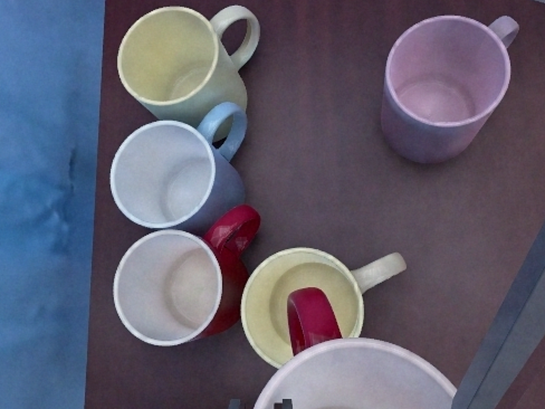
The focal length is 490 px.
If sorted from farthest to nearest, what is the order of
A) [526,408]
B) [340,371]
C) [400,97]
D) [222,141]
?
[222,141] > [400,97] > [526,408] > [340,371]

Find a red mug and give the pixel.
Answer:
[175, 307]

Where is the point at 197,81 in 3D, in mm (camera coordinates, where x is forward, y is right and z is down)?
(463, -72, -117)

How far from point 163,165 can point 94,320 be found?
15.6 cm

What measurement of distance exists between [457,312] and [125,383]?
0.290 meters

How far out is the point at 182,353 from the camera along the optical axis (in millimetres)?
425

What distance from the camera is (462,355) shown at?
385mm

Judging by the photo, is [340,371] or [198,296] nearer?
[340,371]

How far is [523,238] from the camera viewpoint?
39.3 centimetres

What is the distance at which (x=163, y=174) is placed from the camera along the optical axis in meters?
0.436

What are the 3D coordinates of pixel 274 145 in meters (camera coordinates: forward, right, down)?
(0.445, 0.001, -0.054)

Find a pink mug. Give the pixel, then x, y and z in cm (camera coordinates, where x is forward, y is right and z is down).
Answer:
[448, 82], at (41.9, 15.2, -10.5)

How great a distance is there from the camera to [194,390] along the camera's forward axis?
1.369 ft

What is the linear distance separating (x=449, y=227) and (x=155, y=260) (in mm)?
243

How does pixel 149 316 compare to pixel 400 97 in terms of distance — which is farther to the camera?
pixel 400 97

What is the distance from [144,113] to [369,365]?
360 millimetres

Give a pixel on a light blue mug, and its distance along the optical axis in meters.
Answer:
(177, 169), 0.447 meters

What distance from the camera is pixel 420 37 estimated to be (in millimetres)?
357

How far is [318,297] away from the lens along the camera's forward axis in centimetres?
20.8

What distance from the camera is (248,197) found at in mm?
441
